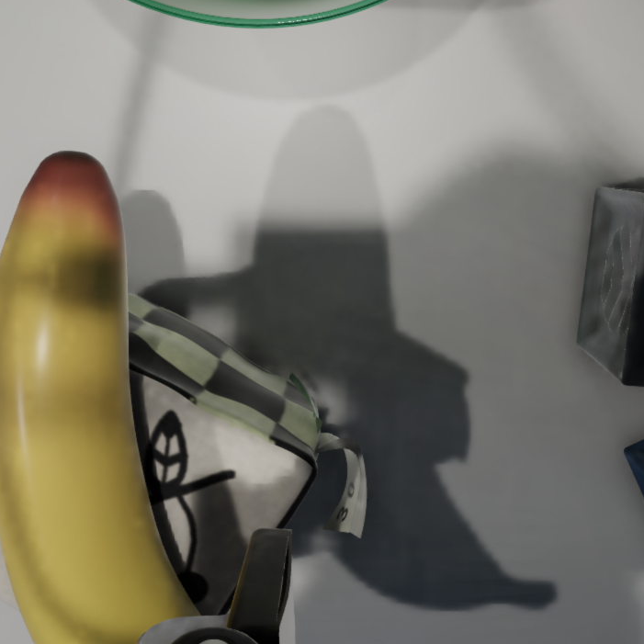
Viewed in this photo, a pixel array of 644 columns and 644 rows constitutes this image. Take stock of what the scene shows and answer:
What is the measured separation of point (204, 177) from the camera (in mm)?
299

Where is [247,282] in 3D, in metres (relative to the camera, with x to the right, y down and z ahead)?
(-0.025, -0.013, 0.305)

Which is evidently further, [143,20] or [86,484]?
[143,20]

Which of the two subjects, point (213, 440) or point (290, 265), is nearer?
point (213, 440)

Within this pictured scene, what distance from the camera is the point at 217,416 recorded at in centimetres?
24.1

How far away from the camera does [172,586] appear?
0.23 metres

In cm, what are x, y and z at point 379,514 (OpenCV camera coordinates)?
(2.1, 6.9, 31.9)

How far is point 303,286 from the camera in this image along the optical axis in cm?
30.5

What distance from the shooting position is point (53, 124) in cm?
29.6

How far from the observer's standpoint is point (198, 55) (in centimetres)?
29.1

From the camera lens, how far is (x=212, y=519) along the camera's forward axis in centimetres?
24.4

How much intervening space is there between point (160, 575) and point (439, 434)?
0.407 ft

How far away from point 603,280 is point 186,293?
139mm

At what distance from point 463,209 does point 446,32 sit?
0.06 meters

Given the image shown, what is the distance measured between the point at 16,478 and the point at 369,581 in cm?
15.7

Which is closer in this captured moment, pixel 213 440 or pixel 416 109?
pixel 213 440

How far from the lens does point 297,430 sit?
26.5cm
